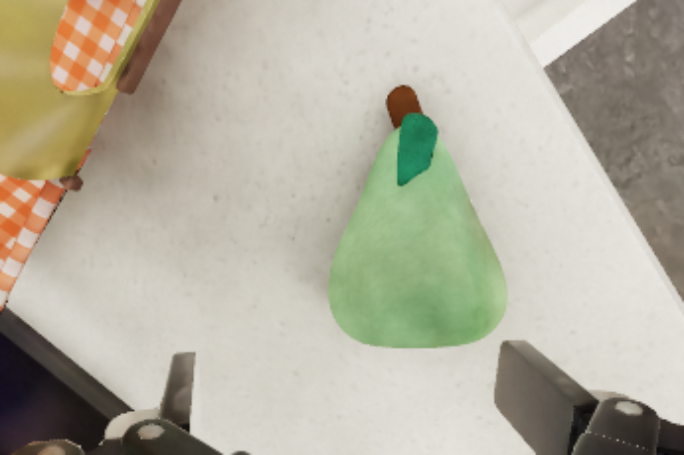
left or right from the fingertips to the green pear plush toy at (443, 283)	Right
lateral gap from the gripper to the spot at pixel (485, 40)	Right by 5.9 cm
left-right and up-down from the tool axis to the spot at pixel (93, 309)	Left by 9.8 cm, then down by 1.8 cm
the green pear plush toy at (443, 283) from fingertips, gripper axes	Right by 3.6 cm, then up by 1.8 cm, then forward by 1.5 cm
